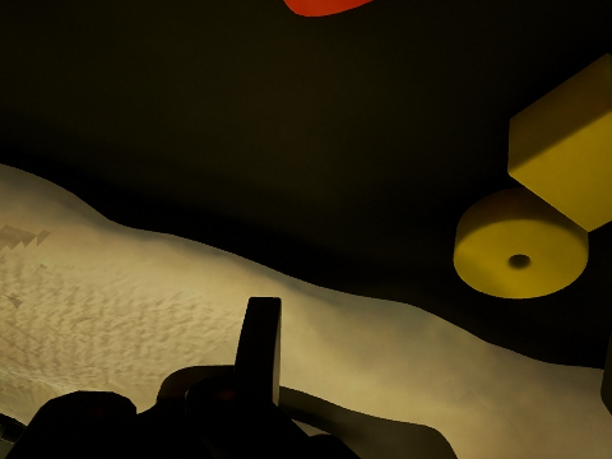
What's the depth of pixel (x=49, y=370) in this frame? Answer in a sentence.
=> In this image, the depth of pixel (x=49, y=370) is roughly 0.240 meters.
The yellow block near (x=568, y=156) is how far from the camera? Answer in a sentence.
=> Along the camera's viewing axis, the yellow block near (x=568, y=156) is 0.171 meters out.
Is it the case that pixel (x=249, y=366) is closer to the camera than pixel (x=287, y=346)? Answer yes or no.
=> Yes
